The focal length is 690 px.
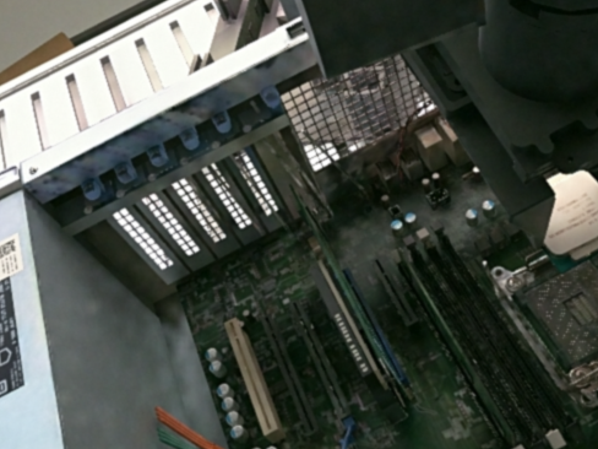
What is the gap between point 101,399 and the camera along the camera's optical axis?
13.21 inches

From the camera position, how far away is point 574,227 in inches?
13.38

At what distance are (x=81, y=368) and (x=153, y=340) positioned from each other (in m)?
0.129

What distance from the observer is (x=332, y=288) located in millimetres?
377

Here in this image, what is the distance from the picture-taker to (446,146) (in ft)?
1.589

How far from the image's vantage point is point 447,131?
1.532 feet

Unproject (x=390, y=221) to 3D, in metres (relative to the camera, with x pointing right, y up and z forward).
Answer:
(0.064, 0.002, 0.476)

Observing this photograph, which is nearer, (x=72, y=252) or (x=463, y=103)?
(x=463, y=103)

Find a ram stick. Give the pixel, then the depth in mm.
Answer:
(445, 330), 388 mm

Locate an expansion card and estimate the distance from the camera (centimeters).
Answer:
(329,288), 37.8 centimeters

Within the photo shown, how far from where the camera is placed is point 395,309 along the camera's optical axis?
436mm

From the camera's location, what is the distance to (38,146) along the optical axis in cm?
67.7

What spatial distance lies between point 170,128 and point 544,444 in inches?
10.26

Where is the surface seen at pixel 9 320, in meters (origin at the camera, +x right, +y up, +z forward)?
(-0.134, -0.045, 0.325)

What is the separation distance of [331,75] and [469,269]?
0.264 metres

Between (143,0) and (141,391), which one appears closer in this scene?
(141,391)

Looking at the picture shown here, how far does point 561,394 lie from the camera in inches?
14.73

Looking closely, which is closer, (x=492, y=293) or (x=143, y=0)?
(x=492, y=293)

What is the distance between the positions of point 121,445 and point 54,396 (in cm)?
5.3
